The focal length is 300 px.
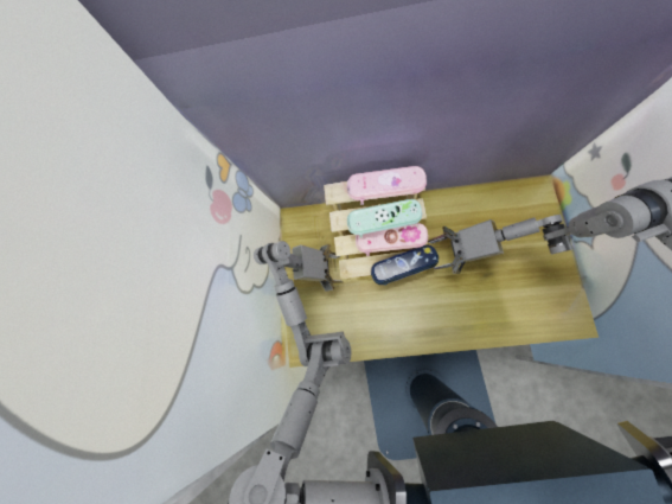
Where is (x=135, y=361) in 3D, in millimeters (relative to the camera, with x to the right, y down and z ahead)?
(-342, 186, 505)

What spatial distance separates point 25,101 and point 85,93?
3.80 inches

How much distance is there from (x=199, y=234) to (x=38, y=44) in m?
0.397

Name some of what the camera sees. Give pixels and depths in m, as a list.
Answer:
- mint green pencil case (404,209): 0.866 m
- pink pencil case (378,187): 0.829 m
- dark blue pencil case (428,253): 0.944 m
- wooden tiered rack (336,195): 0.889 m

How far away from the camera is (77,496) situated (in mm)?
382

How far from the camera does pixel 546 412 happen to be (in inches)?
58.96

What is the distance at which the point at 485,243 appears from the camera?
83.8 centimetres

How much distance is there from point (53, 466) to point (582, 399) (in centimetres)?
200.0

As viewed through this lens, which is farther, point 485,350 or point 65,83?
point 485,350

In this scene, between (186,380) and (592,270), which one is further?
(592,270)

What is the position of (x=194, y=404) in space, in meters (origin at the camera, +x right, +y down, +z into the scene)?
(-0.296, 0.320, 0.618)

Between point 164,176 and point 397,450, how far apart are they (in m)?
1.418

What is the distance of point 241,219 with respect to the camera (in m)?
0.891

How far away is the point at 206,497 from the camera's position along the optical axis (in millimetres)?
1612

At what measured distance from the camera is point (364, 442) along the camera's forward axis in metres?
1.575

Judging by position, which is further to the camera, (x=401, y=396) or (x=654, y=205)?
(x=401, y=396)

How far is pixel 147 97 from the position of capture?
22.76 inches

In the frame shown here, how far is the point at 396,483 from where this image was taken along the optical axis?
0.426 meters
